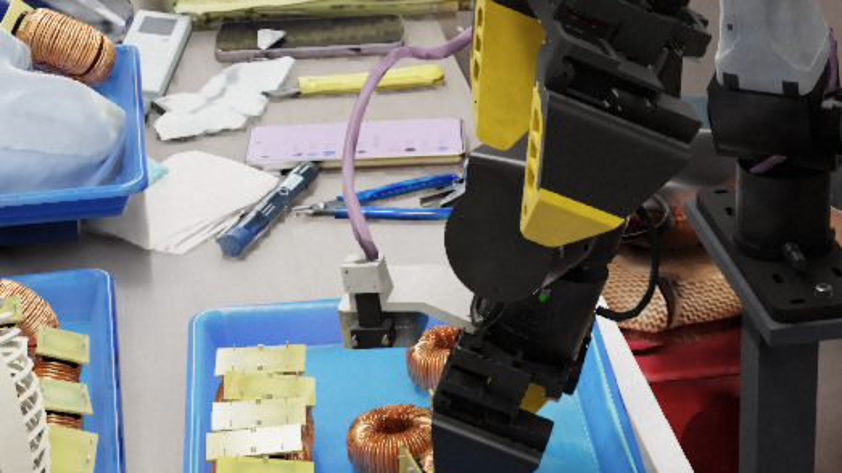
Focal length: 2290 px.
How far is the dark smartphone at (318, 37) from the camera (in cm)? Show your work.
Actual span ≈ 15.8 cm
Opposite edges: (215, 42), (404, 34)
Apparent span = √((404 - 215)² + (42 - 34)²) = 189 px
Distance from the camera = focal length · actual span / apparent span = 2290 · 15.8 / 189 = 191.4 cm
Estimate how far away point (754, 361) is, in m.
1.55
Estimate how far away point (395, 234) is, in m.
1.59
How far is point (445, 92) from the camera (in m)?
1.84
